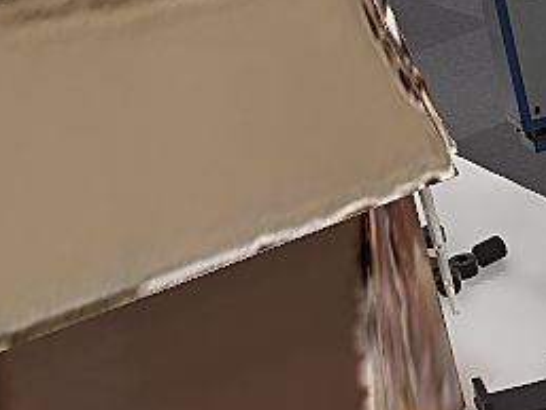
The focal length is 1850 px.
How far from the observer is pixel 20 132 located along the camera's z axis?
2.764ft

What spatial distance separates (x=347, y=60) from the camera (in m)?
0.882

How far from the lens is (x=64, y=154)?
2.772ft

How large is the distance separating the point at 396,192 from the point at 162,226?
111 mm

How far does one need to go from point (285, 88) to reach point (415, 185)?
0.250ft

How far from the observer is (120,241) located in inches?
33.07

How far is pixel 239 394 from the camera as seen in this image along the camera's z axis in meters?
0.961

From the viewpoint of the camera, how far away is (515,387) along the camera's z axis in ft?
3.299

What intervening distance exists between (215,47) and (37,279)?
0.451 feet

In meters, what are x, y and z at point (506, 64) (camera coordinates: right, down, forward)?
(0.131, -0.078, 1.030)

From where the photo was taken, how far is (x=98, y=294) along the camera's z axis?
0.833m

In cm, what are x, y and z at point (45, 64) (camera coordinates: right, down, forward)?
(-10.3, -6.4, 85.0)

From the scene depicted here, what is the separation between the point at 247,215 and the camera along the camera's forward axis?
2.797 feet

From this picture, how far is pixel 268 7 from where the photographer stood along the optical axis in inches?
34.58

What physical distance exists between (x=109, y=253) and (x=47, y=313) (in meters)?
0.038

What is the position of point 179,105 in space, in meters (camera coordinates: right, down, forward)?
(-0.043, -0.046, 0.860)
